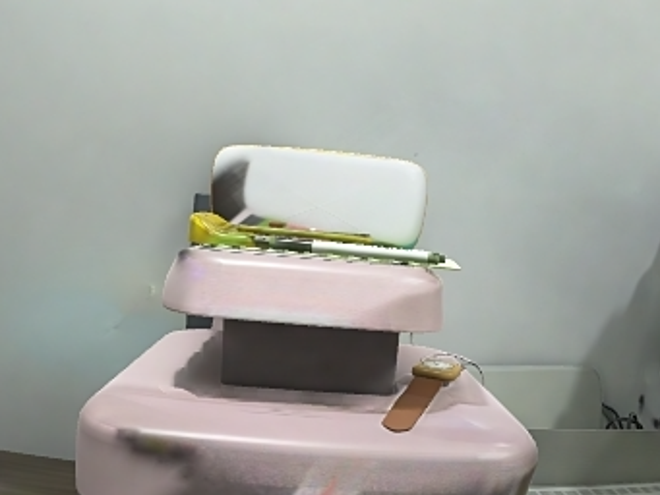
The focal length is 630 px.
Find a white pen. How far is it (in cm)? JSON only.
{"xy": [320, 246], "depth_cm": 50.0}
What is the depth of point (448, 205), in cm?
95.2
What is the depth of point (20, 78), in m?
0.84
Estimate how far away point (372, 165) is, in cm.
64.6
